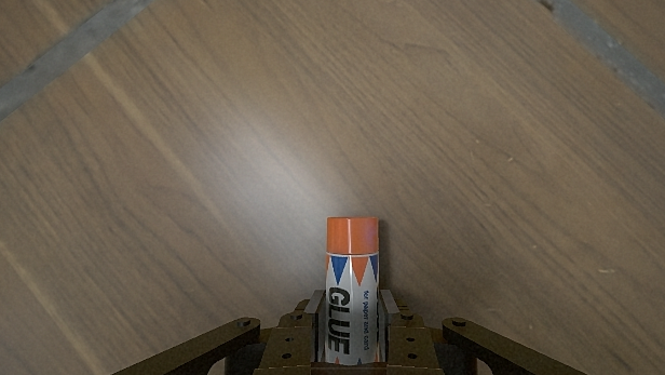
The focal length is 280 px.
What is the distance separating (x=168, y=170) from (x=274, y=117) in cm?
7.2

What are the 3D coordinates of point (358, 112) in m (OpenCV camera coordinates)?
(0.018, -0.047, 0.171)

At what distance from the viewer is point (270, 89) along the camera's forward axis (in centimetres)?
17.7

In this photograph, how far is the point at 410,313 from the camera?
0.108 m

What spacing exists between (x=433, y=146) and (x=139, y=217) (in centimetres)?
18.2

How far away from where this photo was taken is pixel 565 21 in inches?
6.40

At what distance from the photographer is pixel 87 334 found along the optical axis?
0.176 meters

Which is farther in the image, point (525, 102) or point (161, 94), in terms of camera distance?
point (161, 94)

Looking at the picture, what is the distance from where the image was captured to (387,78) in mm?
171

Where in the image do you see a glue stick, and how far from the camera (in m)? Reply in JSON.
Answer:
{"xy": [354, 264], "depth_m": 0.132}

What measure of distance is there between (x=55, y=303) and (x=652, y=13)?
406 mm

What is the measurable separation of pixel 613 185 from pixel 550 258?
0.195 ft

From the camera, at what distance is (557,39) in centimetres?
16.2

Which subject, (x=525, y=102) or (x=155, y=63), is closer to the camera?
(x=525, y=102)

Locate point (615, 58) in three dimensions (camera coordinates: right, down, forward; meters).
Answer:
(0.179, -0.081, 0.158)

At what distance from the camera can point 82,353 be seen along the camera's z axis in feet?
0.577

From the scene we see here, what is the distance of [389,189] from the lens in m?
0.166
